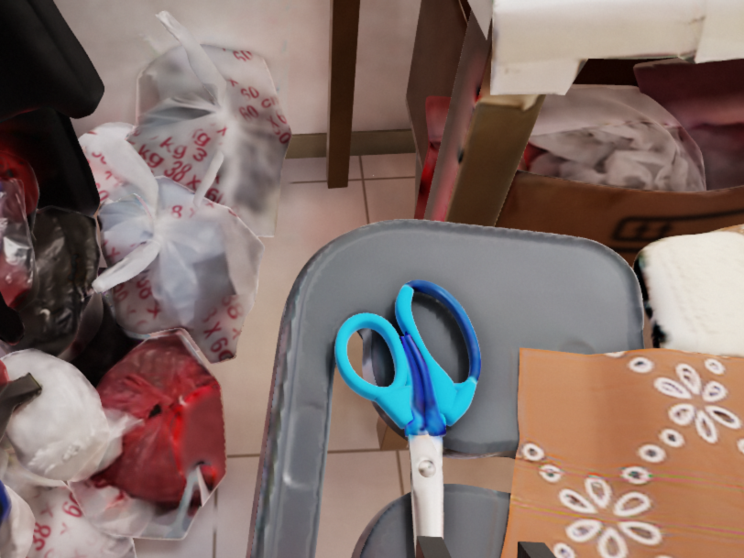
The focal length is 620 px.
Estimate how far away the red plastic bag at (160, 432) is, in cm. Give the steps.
Physical size ≈ 35.4 cm
Opposite edges: (128, 536), (189, 341)
Apparent size = √((189 − 128)² + (536 − 341)²) = 204 px
Distance = focal length × physical size ÷ apparent size = 620 × 35.4 ÷ 204 = 107.6 cm
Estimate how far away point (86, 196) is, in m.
1.179
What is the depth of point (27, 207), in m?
1.071
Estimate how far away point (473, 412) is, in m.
0.305
